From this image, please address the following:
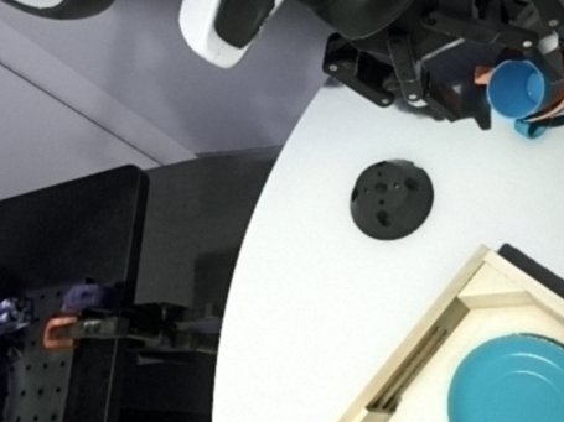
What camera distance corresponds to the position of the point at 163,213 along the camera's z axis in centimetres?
209.4

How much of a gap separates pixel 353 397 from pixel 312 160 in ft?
0.708

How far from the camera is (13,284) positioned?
682 mm

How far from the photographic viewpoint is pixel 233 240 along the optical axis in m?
1.888

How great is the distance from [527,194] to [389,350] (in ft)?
0.522

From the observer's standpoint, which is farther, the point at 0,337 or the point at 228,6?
the point at 0,337

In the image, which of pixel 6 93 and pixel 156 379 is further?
pixel 6 93

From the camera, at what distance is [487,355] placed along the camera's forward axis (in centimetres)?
37.8

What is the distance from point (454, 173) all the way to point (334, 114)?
0.137m

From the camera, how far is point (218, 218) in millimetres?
1954

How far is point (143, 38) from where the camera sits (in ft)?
4.619

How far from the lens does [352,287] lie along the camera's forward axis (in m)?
0.453

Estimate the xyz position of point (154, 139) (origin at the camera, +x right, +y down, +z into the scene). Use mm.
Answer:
(-456, -258, 1982)

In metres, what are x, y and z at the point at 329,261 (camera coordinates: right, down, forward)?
(0.041, 0.044, 0.472)

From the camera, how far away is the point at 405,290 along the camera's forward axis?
43.0 centimetres

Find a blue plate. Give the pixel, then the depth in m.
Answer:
[498, 415], 0.364 m

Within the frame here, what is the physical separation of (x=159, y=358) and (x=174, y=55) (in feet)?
3.224

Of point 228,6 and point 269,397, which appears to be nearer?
point 228,6
